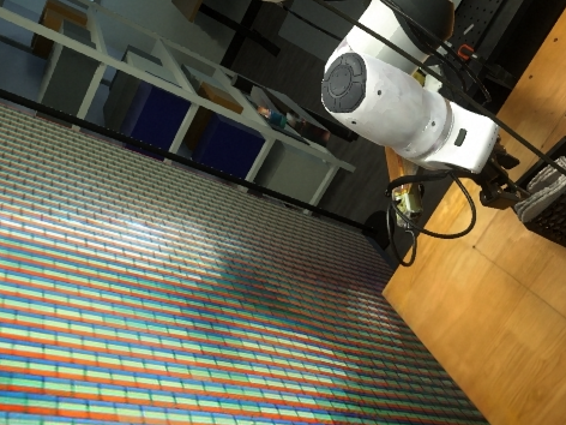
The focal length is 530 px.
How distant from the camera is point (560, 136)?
93.9cm

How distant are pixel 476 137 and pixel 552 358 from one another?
1.496ft

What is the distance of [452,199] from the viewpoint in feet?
3.640

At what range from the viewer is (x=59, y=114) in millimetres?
1812

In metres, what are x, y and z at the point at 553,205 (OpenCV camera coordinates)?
(0.403, -0.010, 0.769)

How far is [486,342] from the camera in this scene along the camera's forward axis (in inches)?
37.25

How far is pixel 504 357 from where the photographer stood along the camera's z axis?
909mm

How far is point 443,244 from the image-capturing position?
1096 mm

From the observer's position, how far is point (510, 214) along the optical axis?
981 mm

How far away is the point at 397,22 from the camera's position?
1.981ft

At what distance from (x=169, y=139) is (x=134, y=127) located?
16.5 centimetres

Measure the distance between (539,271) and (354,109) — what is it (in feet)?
1.761

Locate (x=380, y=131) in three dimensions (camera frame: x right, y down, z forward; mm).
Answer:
(110, -91, 593)

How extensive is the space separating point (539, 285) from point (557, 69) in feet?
1.372

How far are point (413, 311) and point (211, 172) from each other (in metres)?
1.191

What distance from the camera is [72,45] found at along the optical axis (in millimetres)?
2132

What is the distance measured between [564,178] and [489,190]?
0.166m

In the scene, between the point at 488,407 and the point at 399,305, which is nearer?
the point at 488,407

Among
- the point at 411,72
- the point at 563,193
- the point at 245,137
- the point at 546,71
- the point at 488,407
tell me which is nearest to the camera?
the point at 411,72

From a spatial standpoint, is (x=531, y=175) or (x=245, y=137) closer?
(x=531, y=175)

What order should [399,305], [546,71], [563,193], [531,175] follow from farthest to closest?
[399,305] → [546,71] → [531,175] → [563,193]

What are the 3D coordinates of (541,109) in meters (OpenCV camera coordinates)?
(0.495, -0.196, 0.989)

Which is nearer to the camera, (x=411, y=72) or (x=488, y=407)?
(x=411, y=72)
